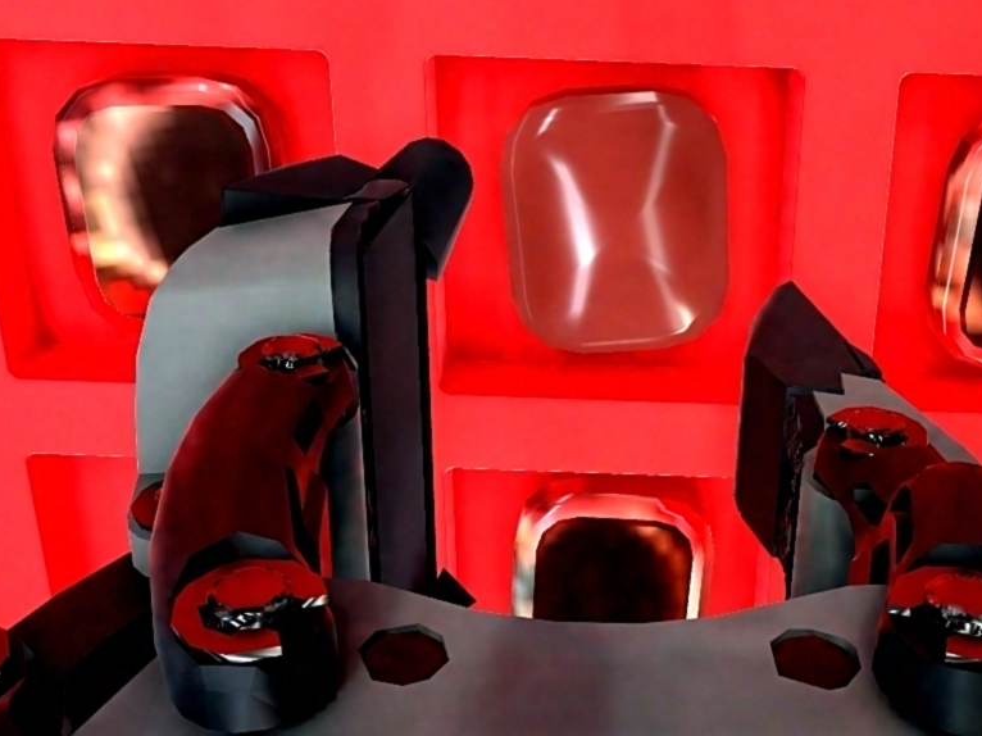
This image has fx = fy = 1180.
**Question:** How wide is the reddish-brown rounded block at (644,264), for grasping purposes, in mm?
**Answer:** Approximately 33 mm.

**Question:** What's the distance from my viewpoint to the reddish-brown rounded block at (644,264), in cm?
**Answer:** Approximately 17.2 cm.

